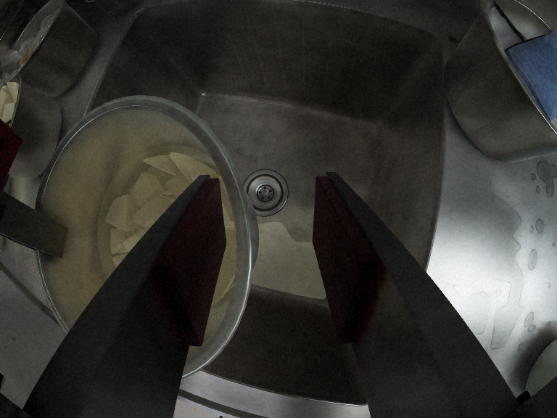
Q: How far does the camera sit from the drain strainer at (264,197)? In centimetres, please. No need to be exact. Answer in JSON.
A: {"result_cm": 64}
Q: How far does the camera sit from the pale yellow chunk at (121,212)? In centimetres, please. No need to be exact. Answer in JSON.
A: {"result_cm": 18}
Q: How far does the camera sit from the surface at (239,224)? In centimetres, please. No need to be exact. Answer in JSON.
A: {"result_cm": 11}
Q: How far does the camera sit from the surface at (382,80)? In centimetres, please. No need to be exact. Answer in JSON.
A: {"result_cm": 42}
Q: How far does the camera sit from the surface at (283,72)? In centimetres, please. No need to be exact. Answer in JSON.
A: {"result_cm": 49}
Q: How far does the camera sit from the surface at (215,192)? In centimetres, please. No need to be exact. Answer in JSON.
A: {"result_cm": 7}
